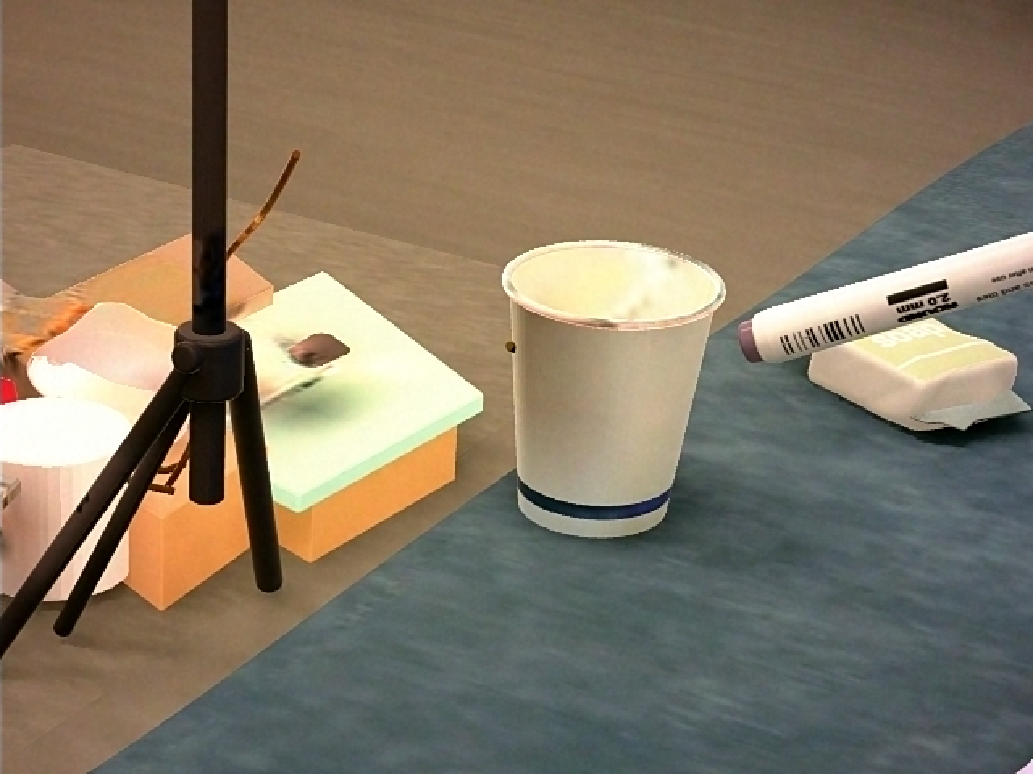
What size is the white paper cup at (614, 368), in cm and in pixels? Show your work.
Physical size ≈ 10.6 cm
Edges: (614, 241), (614, 536)
Size in pixels = 536 - 241 = 295 px
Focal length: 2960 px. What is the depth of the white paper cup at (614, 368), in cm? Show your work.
Distance from the camera = focal length * physical size / size in pixels = 2960 * 10.6 / 295 = 106.4 cm
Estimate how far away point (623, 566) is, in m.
0.995
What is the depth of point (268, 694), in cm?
90.4
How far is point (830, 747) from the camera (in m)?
0.891
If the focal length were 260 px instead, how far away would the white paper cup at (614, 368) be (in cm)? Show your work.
Distance from the camera = focal length * physical size / size in pixels = 260 * 10.6 / 295 = 9.3 cm
